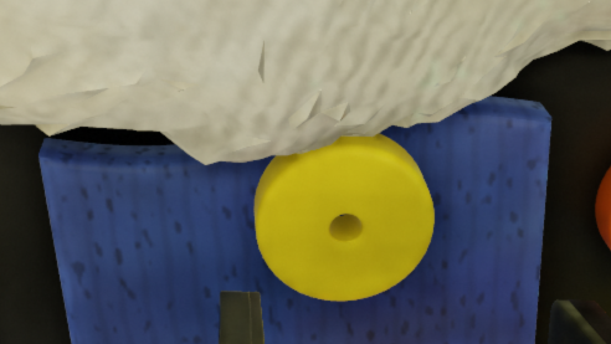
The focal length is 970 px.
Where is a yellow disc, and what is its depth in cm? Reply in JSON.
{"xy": [319, 185], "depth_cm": 19.0}
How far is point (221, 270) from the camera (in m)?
0.210
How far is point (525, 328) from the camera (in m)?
0.219
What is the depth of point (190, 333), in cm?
21.6
